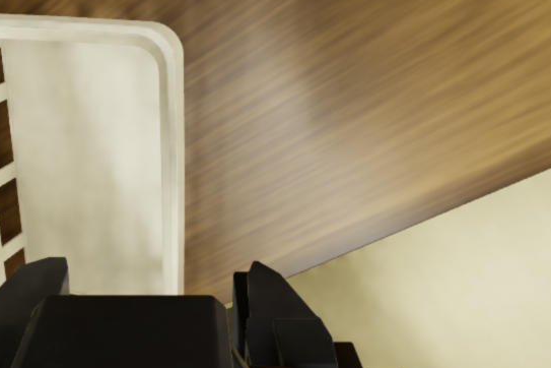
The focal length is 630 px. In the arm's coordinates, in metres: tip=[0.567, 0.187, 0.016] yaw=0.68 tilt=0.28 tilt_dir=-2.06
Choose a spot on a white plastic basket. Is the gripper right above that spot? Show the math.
White plastic basket: pixel (101, 151)
Spot straight below the gripper: (163, 259)
Gap right in the picture: about -0.039 m
Gap up in the picture: about 0.003 m
Picture right, in the arm's axes = (cos(yaw), sin(yaw)) = (cos(0.68), sin(0.68)) = (0.778, 0.629)
Picture up, in the arm's axes = (-sin(yaw), cos(yaw)) = (-0.629, 0.778)
Move = gap right * picture right + gap up * picture up = -0.039 * (0.778, 0.629) + 0.003 * (-0.629, 0.778) = (-0.032, -0.022) m
New position = tip + move = (0.567, 0.187) + (-0.032, -0.022) = (0.535, 0.165) m
Distance to move = sqrt((-0.032)^2 + (-0.022)^2) = 0.039 m
Lined up (within 0.02 m)? 0.039 >= 0.02, so no
